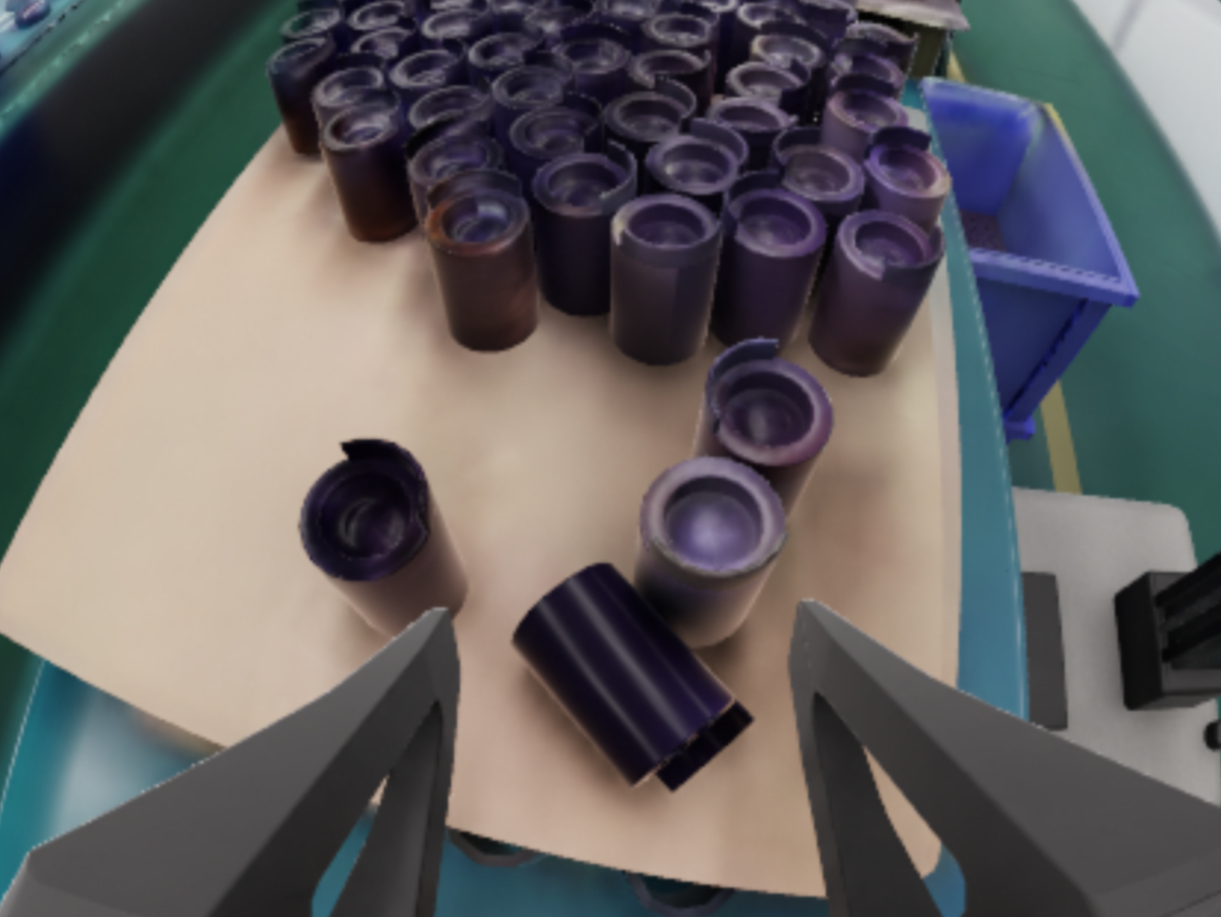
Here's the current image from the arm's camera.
Before I do anything, I need to know how wide the dark purple cylinder at (676, 296) is. approximately 2.9 centimeters
Report the longest visible dimension of the dark purple cylinder at (676, 296). approximately 5.0 centimeters
What's the camera depth reading for the dark purple cylinder at (676, 296)? approximately 19.6 centimeters
